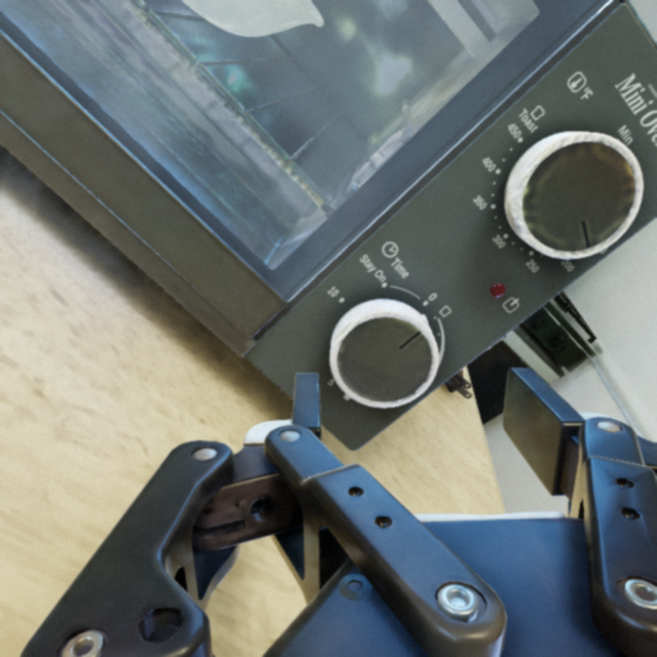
Which one's further back, the point at x=632, y=85 or the point at x=58, y=515?

the point at x=632, y=85

From the camera's point of view, is the point at x=534, y=190 more than 10 in away?

no

depth from camera for the point at x=130, y=299
Give it in inches.

9.0 in

